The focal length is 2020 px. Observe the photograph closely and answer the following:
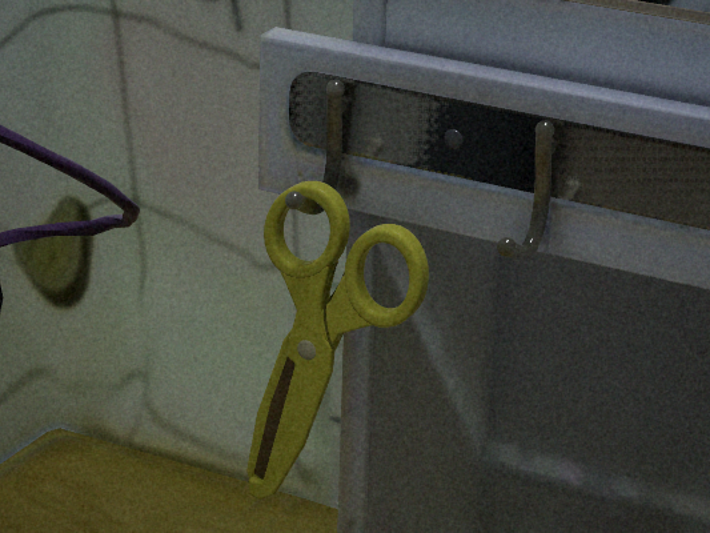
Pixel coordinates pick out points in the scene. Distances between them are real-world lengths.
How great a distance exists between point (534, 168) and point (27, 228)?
268 millimetres

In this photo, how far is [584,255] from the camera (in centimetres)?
68.5

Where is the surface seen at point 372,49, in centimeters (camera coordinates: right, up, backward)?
(0.6, 7.5, -70.1)

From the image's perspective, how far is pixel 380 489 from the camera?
0.790 m

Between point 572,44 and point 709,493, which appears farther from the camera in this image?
point 709,493

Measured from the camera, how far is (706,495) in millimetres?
851

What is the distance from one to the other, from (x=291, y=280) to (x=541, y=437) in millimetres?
203

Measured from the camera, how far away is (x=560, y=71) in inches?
26.70

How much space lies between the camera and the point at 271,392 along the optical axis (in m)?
0.743

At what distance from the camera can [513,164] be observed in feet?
2.241

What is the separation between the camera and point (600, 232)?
2.229 feet

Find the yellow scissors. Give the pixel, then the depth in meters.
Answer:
[284,396], 0.739 meters

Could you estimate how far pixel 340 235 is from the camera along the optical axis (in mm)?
702

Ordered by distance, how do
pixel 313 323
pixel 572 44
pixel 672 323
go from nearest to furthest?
pixel 572 44
pixel 313 323
pixel 672 323

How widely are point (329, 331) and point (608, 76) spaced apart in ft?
0.443

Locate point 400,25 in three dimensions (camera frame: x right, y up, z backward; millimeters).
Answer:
(16, 83, -700)

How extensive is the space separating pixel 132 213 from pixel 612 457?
235mm

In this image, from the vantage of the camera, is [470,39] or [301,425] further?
[301,425]
